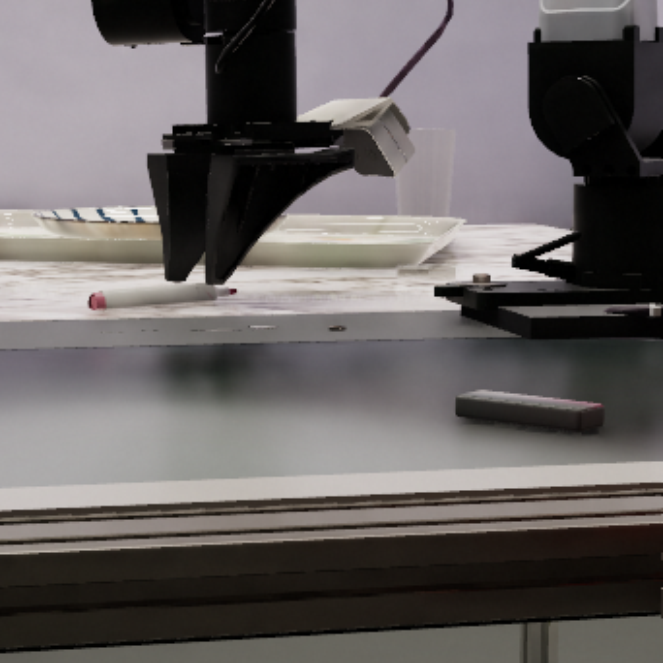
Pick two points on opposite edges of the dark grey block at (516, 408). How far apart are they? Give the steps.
Real span ≈ 6.2 cm
Edge pixels: (455, 402), (604, 419)
Span in pixels = √((604 − 455)² + (419 − 402)²) = 150 px
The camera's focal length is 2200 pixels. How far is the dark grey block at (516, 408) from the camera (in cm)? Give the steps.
Distance from the camera = focal length × real span ÷ span in pixels = 2200 × 6.2 ÷ 150 = 90.9 cm
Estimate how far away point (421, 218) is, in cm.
188.0
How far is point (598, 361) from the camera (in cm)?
108.5
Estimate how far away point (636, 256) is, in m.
1.239
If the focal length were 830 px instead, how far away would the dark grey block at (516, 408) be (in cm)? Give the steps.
Distance from the camera = focal length × real span ÷ span in pixels = 830 × 6.2 ÷ 150 = 34.3 cm
